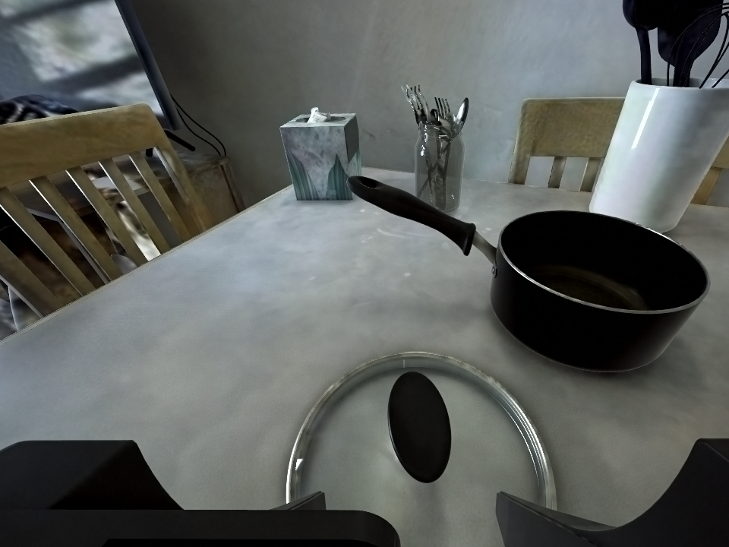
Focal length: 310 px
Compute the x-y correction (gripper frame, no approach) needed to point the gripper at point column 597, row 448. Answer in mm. right: 134; down: 46
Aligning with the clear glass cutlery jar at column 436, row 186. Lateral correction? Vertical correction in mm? right: 47; up: 141
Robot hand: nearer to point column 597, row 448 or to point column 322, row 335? point column 597, row 448
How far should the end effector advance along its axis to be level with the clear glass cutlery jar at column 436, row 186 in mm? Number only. 403
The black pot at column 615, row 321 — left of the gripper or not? No.
